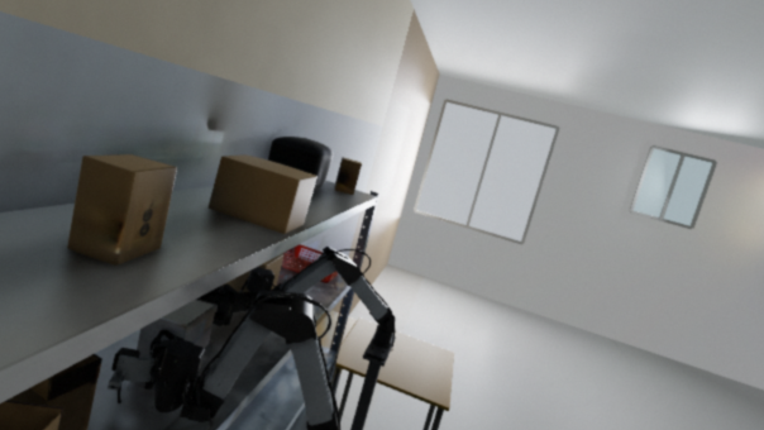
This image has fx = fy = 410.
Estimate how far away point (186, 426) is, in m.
0.860
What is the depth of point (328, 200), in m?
1.520
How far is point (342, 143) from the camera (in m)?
2.468
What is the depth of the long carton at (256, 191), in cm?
102.3
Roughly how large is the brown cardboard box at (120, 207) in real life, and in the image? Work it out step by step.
Physical size: about 18.1 cm
Opposite edges: (109, 262), (131, 154)
Size in pixels = sqrt((131 - 109)^2 + (262 - 154)^2) = 110 px
